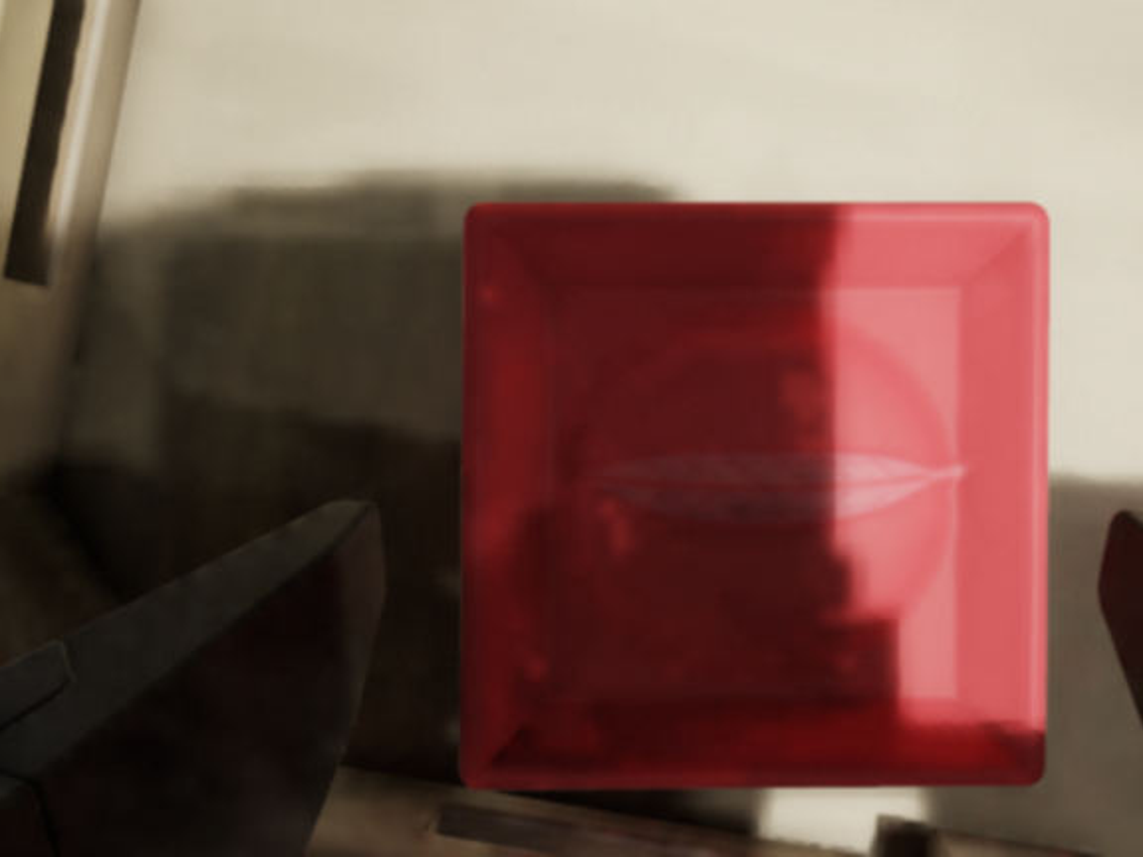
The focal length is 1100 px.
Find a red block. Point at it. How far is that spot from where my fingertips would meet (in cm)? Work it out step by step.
Where the fingertips would meet: at (744, 556), depth: about 11.0 cm
Red block: at (647, 554), depth: about 10.1 cm
Ahead = object depth - fingertip depth = 10.1 - 11.0 = -0.9 cm
Right of the fingertips: about -0.9 cm
Down from the fingertips: about -0.1 cm
Total distance = sqrt(ahead^2 + right^2 + down^2) = sqrt((-0.9)^2 + (-0.9)^2 + (-0.1)^2) = 1.3 cm
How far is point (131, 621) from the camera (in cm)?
7.7
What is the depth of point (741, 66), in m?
0.154
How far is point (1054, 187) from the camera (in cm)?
15.4
